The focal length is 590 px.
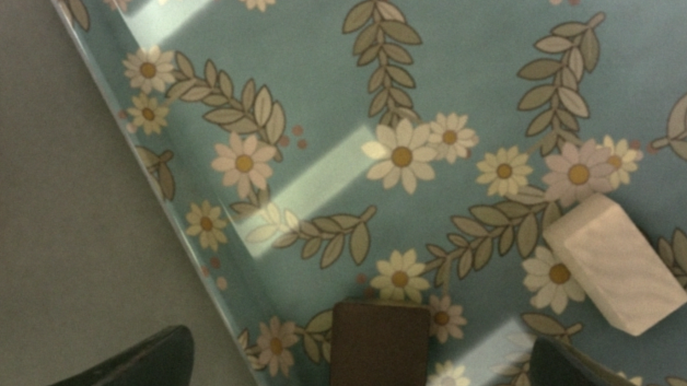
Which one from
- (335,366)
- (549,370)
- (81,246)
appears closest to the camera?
(549,370)

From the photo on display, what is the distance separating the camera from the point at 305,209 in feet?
0.587

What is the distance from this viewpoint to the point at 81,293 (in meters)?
0.192

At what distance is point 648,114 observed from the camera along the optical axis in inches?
6.66

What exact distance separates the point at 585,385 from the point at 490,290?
0.219ft

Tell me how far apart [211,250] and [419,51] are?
8.4 cm

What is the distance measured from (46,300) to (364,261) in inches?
4.15

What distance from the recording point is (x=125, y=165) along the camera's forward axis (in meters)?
0.188

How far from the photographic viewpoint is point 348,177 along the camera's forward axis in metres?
0.177

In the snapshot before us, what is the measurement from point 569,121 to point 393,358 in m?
0.084

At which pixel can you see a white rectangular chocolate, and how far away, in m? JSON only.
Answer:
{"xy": [632, 285], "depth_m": 0.160}

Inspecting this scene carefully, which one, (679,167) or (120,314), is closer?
(679,167)

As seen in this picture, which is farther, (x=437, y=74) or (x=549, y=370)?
(x=437, y=74)

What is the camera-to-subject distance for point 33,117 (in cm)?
18.8

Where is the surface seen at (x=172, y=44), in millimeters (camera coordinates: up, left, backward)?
(44, 51, -177)

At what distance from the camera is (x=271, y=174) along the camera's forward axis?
17.9cm

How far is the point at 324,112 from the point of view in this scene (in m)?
0.175

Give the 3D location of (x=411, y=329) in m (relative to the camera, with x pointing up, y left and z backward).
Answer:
(-0.038, -0.019, -0.164)
